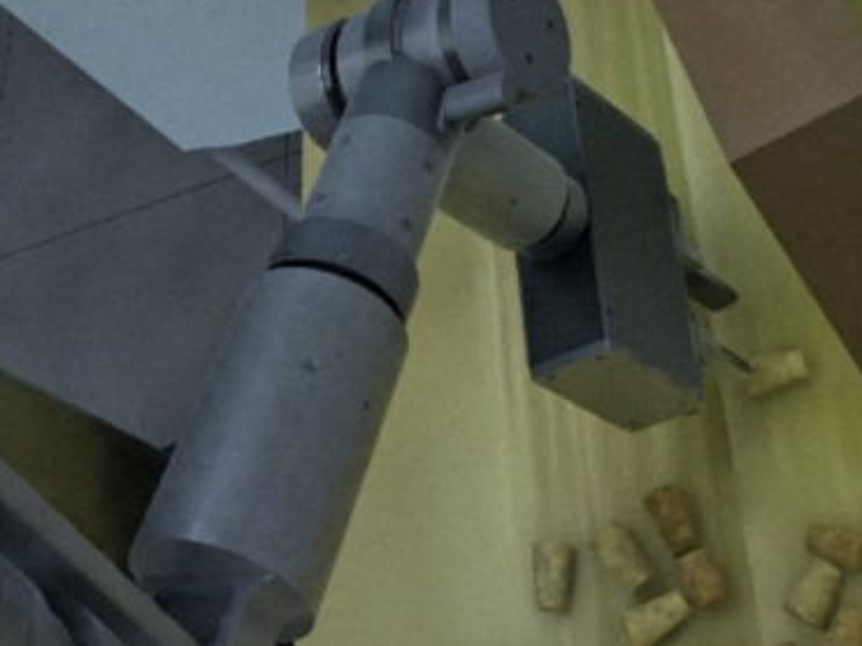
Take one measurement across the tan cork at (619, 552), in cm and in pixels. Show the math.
Physical span ≈ 4.1 cm
Endpoints: (599, 528), (650, 589)
Apparent span = √((650 − 599)² + (589 − 528)²) = 80 px
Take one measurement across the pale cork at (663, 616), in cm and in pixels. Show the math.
Physical span ≈ 3.7 cm
Endpoints: (625, 636), (689, 604)
Apparent span = √((689 − 625)² + (636 − 604)²) = 72 px
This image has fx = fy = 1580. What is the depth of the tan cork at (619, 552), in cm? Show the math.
Distance from the camera = focal length × physical span / apparent span = 1580 × 4.1 / 80 = 81.0 cm
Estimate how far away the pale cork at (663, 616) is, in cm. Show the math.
Distance from the camera = focal length × physical span / apparent span = 1580 × 3.7 / 72 = 81.2 cm
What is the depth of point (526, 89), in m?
0.581
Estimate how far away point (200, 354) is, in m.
2.143
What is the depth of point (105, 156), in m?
2.460
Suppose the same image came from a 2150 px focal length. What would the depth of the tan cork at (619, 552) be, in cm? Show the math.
Distance from the camera = focal length × physical span / apparent span = 2150 × 4.1 / 80 = 110.2 cm
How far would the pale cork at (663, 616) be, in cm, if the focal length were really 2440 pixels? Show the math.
Distance from the camera = focal length × physical span / apparent span = 2440 × 3.7 / 72 = 125.4 cm
